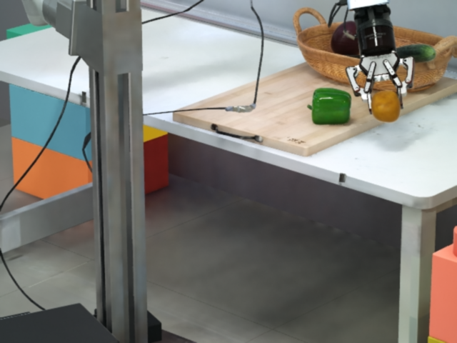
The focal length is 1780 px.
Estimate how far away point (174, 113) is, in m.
3.75
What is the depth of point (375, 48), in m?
3.58
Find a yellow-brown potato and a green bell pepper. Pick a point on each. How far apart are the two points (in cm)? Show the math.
Yellow-brown potato: pixel (387, 105), depth ≈ 352.4 cm
Green bell pepper: pixel (331, 111), depth ≈ 364.4 cm
Offset across the image ≈ 10.4 cm
Depth offset = 364.4 − 352.4 = 12.0 cm
Total distance = √(offset across the image² + depth offset²) = √(10.4² + 12.0²) = 15.9 cm
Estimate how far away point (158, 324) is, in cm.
370.3
